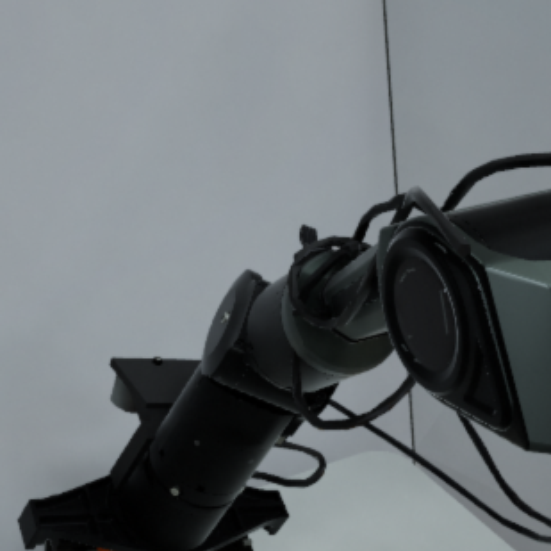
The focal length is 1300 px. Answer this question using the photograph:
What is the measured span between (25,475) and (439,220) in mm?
671

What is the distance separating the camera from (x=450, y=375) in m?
0.410

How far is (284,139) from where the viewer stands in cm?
102.4

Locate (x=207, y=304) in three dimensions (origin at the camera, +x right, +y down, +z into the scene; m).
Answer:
(-0.053, 0.022, 1.030)

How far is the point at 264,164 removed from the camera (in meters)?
1.021

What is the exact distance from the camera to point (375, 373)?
1129 mm

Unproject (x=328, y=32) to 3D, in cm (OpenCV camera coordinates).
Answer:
(4.2, -19.0, 101.8)

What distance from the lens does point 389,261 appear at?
0.431 m

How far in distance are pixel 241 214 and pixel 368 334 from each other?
1.596 ft

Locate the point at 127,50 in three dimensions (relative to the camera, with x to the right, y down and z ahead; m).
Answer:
(-0.107, -0.162, 0.942)

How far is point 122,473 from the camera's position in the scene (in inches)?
29.05

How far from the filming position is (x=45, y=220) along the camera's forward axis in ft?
3.105

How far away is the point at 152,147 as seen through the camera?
971 millimetres

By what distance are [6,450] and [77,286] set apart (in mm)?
134

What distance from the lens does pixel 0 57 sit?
0.899 m
